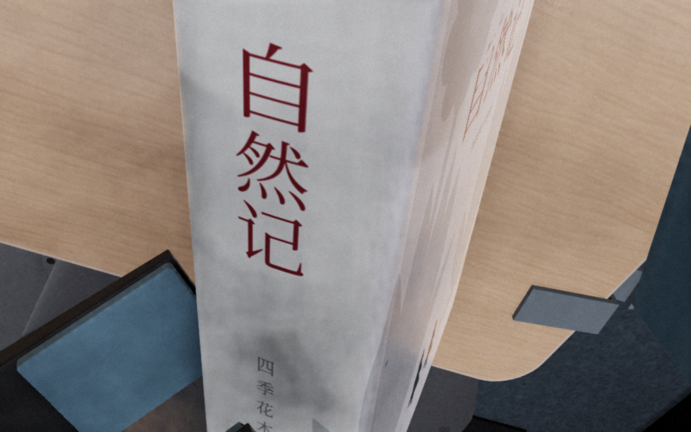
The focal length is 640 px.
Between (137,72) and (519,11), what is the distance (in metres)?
0.14

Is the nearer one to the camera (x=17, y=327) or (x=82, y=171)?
(x=82, y=171)

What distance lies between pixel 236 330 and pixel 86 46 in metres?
0.16

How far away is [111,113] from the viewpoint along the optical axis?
0.808ft

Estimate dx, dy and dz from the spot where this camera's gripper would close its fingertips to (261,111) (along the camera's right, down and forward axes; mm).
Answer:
(-7, -11, 16)

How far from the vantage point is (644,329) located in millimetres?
1238

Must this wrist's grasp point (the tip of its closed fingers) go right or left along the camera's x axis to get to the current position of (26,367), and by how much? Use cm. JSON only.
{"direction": "left", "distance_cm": 6.3}

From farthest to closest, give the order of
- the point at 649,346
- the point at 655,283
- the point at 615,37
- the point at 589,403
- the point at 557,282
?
the point at 589,403 > the point at 649,346 > the point at 557,282 > the point at 615,37 > the point at 655,283

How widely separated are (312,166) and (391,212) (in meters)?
0.01

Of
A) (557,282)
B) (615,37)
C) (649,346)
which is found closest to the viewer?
(615,37)

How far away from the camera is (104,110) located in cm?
24.5

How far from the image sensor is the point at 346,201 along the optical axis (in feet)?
0.30

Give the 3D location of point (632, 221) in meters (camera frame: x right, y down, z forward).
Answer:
(0.132, 0.003, 0.292)

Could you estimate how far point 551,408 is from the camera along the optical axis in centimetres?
138.4

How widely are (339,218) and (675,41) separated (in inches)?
7.95

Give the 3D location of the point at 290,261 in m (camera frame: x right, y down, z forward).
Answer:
(-0.009, 0.007, 0.102)

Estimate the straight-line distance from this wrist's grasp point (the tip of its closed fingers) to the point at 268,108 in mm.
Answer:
20

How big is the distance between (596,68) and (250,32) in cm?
19.8

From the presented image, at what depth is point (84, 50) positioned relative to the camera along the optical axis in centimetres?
23.0

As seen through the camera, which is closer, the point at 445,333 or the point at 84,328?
the point at 84,328

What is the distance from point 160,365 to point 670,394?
1477 millimetres

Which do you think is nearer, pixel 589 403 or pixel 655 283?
pixel 655 283

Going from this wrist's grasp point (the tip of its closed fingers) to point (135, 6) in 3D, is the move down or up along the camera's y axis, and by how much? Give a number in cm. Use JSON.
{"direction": "up", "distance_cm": 7.0}

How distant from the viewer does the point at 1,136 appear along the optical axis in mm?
250

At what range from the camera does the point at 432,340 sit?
226 mm

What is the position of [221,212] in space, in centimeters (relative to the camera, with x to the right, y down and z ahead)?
(-2.0, 0.0, 10.2)

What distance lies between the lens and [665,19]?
233 mm
